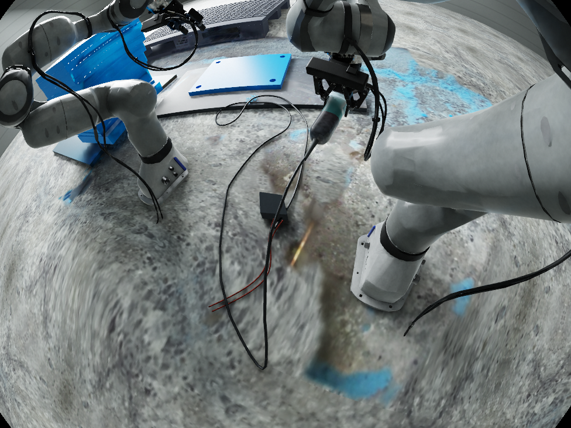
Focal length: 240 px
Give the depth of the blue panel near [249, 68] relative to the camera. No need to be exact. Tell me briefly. Approximately 1.03 m.
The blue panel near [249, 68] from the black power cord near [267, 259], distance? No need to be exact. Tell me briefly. Straight line: 1.01 m.
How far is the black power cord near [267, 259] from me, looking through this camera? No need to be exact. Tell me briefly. Roughly 0.45 m.
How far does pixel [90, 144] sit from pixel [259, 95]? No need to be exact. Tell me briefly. About 0.98 m.
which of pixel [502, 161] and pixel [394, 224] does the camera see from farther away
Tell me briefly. Probably pixel [394, 224].
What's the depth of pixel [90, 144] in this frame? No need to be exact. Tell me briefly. 0.96 m from the camera.
